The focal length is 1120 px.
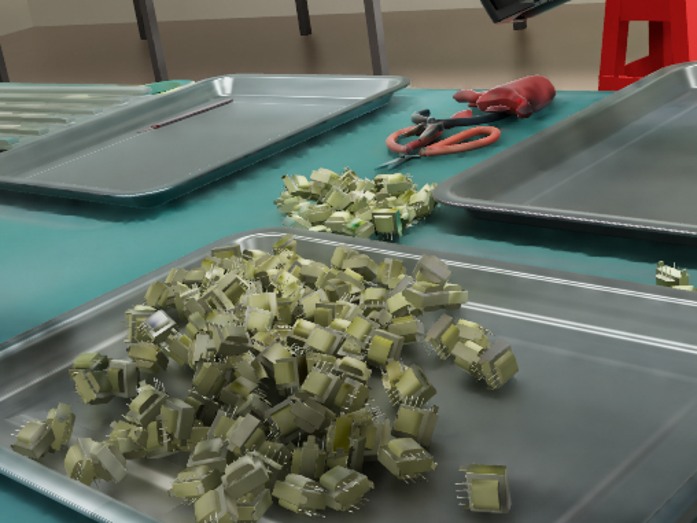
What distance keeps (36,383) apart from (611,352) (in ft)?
0.987

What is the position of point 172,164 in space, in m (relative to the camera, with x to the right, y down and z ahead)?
(-0.158, -0.087, 0.995)

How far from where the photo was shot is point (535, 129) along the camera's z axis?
0.938 m

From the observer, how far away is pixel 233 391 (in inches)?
20.60

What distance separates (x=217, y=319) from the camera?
1.896ft

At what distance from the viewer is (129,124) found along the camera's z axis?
3.789ft

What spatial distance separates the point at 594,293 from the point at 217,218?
1.136 ft

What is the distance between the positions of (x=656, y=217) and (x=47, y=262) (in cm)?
41.6

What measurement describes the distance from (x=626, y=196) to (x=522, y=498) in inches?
13.90

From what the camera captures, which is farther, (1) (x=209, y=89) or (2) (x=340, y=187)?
(1) (x=209, y=89)

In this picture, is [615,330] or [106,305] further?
[106,305]

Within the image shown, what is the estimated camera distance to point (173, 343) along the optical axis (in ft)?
1.905

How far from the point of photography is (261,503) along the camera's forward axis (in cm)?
44.1

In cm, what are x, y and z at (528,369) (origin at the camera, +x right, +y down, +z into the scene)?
(8.5, 5.1, 53.8)

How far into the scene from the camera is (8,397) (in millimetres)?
589

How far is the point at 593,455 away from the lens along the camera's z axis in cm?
46.2

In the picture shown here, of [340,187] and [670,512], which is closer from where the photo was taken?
[670,512]
